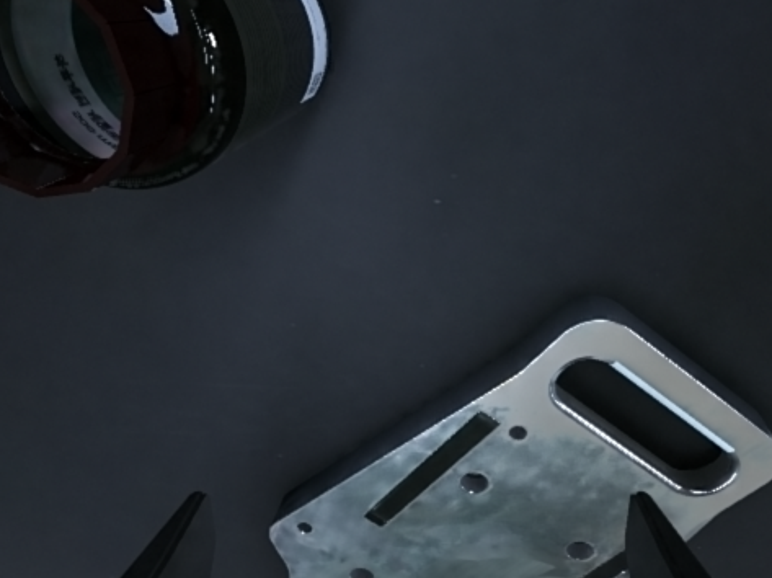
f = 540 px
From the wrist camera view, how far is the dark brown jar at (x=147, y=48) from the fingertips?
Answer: 4.1 in
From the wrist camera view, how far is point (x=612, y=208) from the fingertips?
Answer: 6.2 in
